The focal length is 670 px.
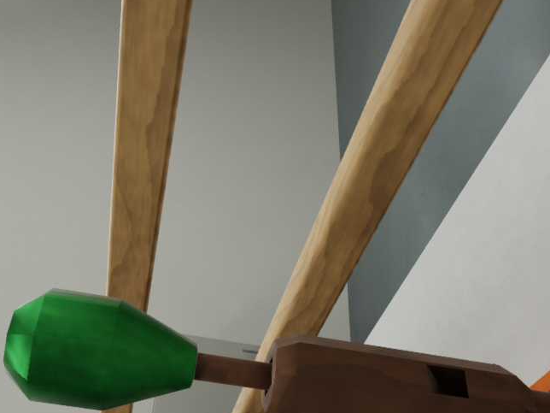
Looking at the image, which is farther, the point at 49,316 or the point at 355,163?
the point at 355,163

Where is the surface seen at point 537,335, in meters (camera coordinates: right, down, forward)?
(0.116, 0.058, 0.300)

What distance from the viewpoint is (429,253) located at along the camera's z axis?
1.440 feet

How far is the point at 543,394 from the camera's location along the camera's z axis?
0.102 metres

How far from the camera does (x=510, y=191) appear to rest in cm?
35.1

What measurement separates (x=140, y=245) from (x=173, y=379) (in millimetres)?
52

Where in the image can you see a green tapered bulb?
(112, 346)

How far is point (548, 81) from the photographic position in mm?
338

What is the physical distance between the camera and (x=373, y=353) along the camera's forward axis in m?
0.096

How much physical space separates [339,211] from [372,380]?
41 mm

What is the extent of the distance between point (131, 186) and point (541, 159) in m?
0.255

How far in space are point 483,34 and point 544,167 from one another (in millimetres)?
245

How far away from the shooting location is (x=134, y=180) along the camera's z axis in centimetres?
12.4

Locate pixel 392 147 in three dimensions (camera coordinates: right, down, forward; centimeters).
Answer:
(2.0, -1.0, 11.5)

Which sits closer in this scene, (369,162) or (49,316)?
(49,316)

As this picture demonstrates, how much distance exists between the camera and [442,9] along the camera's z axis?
3.78 inches

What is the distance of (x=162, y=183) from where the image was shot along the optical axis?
12.5 cm
